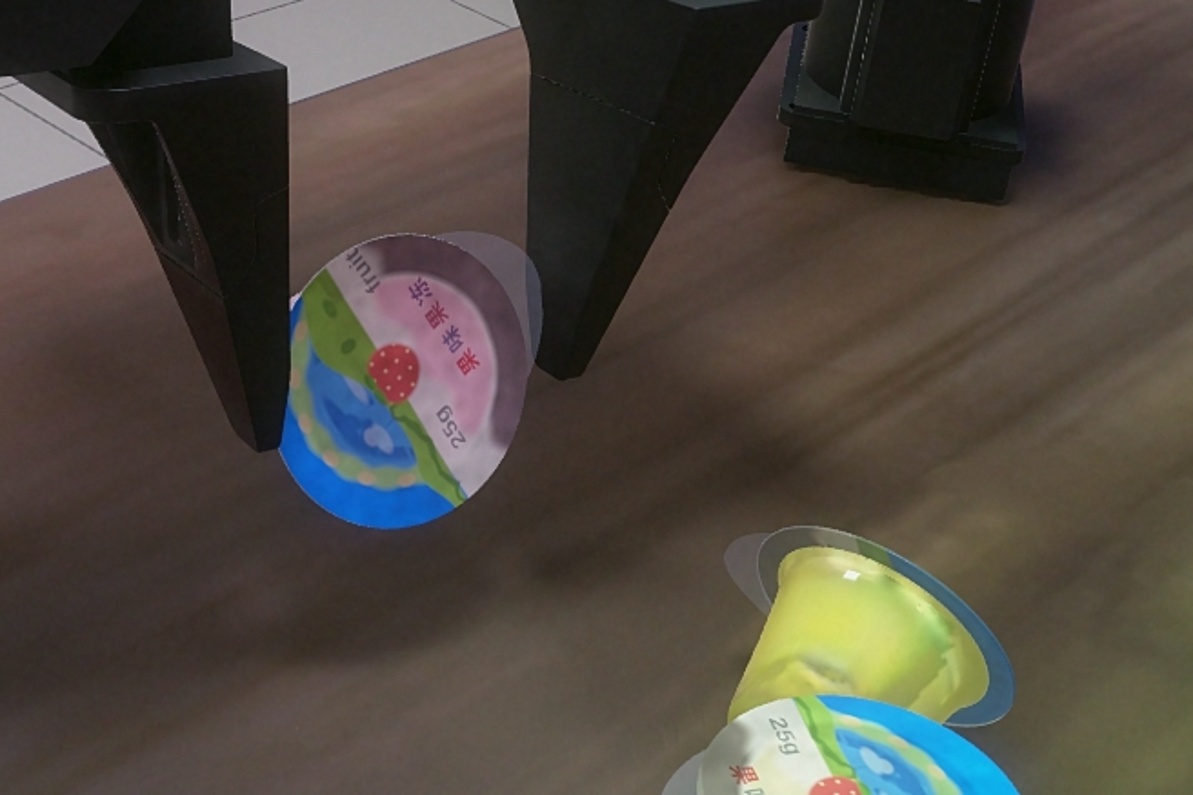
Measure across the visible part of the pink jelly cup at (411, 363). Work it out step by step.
Physical size ≈ 4.9 cm
Endpoints: (398, 527), (423, 234)
Size in the image = √((423 - 398)² + (527 - 234)²) = 294 px
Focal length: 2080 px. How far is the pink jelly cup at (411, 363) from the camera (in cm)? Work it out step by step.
Distance = focal length × physical size / size in the image = 2080 × 4.9 / 294 = 34.7 cm
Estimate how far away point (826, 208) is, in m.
0.538
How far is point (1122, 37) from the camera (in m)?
0.661
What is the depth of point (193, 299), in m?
0.322
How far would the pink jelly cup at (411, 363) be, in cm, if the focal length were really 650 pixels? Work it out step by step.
Distance = focal length × physical size / size in the image = 650 × 4.9 / 294 = 10.8 cm
